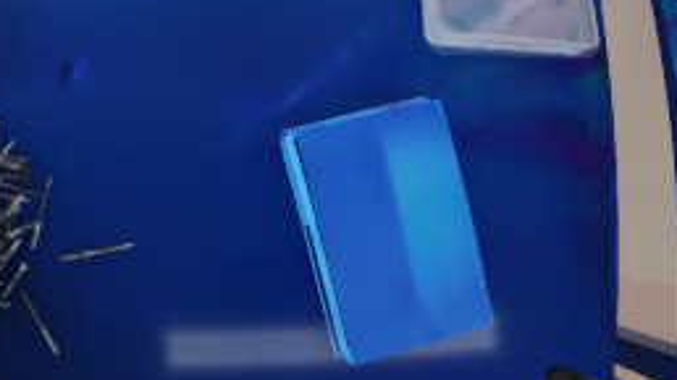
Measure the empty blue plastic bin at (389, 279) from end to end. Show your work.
True size ~ 13.3 cm
Endpoints: (359, 113), (417, 345)
Apparent size = sqrt((417 - 359)**2 + (345 - 113)**2) = 239 px
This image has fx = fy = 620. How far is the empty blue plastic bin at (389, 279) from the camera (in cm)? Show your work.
Distance from the camera = focal length * true size / apparent size = 620 * 13.3 / 239 = 34.5 cm
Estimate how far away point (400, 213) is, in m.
0.327
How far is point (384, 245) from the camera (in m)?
0.326
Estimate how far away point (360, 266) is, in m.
0.325
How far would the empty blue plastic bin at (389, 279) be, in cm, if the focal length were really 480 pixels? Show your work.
Distance from the camera = focal length * true size / apparent size = 480 * 13.3 / 239 = 26.7 cm
